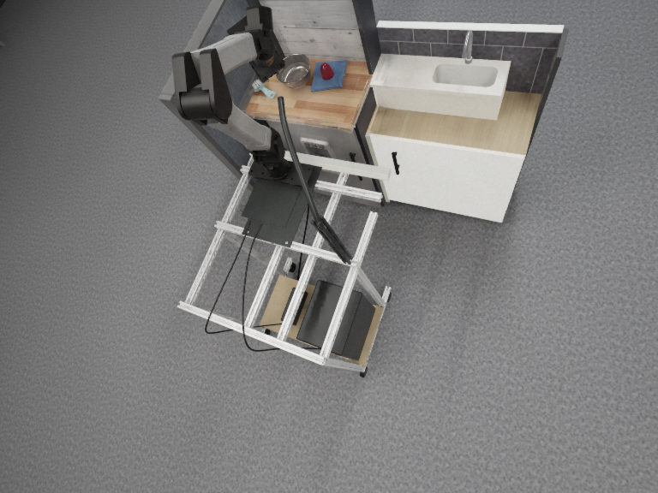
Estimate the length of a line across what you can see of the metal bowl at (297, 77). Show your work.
Actual span ≈ 11.8 cm
Edges: (287, 87), (303, 54)
Apparent span = √((303 − 287)² + (87 − 54)²) = 37 px
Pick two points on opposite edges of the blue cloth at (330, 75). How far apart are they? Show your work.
Actual span ≈ 10.4 cm
Edges: (313, 77), (345, 74)
Apparent span = √((345 − 313)² + (77 − 74)²) = 32 px
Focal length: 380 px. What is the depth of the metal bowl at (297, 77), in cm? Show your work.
Depth = focal length × actual span / apparent span = 380 × 11.8 / 37 = 121.2 cm
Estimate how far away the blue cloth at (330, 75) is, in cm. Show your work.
Depth = focal length × actual span / apparent span = 380 × 10.4 / 32 = 123.5 cm
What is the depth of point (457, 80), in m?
1.123
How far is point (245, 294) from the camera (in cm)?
169.0
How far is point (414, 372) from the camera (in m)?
1.386
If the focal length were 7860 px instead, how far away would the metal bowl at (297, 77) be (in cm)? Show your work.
Depth = focal length × actual span / apparent span = 7860 × 11.8 / 37 = 2506.7 cm
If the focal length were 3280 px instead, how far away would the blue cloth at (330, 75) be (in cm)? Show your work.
Depth = focal length × actual span / apparent span = 3280 × 10.4 / 32 = 1066.0 cm
